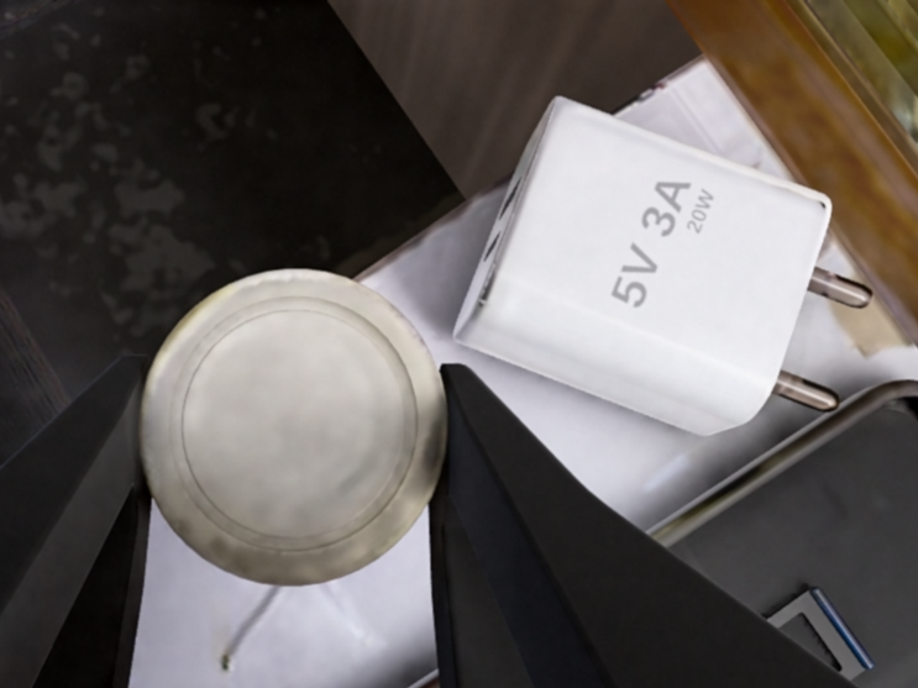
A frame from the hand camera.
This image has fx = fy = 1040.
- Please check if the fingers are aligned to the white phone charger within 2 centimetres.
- nope
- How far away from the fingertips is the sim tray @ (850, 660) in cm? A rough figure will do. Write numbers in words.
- twelve centimetres
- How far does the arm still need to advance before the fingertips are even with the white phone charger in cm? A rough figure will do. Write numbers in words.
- five centimetres
